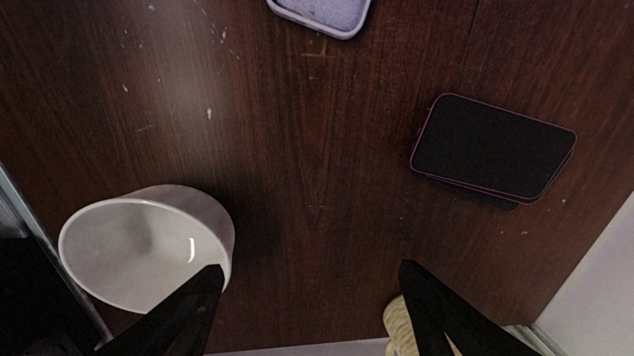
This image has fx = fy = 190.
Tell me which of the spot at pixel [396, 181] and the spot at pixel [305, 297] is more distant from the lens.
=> The spot at pixel [305, 297]
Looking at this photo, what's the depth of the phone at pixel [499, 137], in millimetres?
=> 173 mm
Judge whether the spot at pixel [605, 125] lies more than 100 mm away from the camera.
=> Yes
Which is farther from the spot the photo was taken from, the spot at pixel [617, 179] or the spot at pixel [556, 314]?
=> The spot at pixel [556, 314]
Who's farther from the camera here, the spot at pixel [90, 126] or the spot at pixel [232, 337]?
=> The spot at pixel [232, 337]
